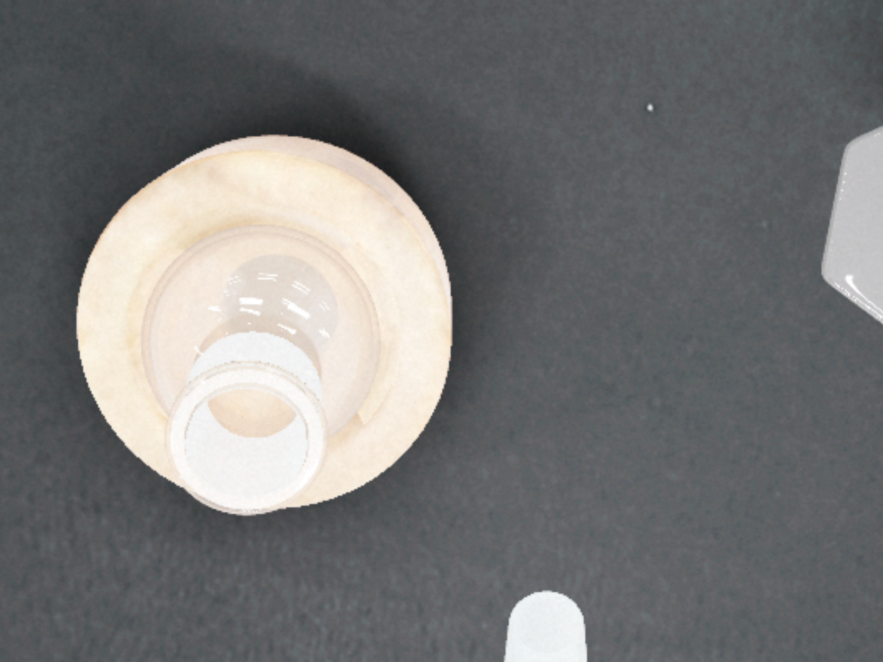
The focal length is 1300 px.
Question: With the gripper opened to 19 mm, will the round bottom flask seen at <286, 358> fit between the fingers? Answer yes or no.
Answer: no

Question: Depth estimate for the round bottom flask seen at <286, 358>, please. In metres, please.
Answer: 0.225

